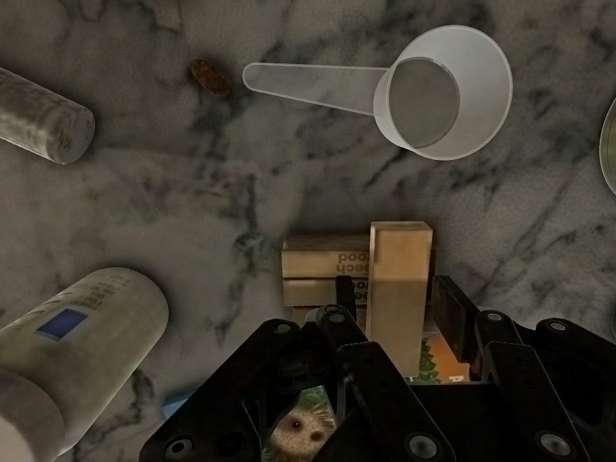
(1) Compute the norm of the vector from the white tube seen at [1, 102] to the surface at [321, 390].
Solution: 20.8 centimetres
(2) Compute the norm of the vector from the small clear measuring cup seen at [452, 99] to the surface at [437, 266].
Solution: 8.9 centimetres
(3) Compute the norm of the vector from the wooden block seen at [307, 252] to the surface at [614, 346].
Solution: 11.8 centimetres
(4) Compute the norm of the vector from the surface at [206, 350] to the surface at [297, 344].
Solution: 12.5 centimetres
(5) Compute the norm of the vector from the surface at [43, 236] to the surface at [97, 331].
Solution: 8.1 centimetres
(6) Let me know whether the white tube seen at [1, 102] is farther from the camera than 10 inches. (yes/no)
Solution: no
